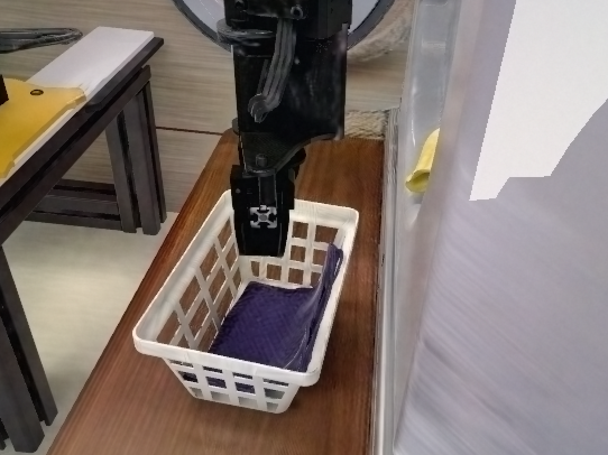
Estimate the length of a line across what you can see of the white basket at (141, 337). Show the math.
True size ~ 10.0 cm
Edge pixels: (169, 276), (334, 318)
Apparent size = sqrt((334 - 169)**2 + (318 - 276)**2) = 170 px
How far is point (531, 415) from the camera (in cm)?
25.9
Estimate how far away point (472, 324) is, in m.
0.229
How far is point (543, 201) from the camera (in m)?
0.194
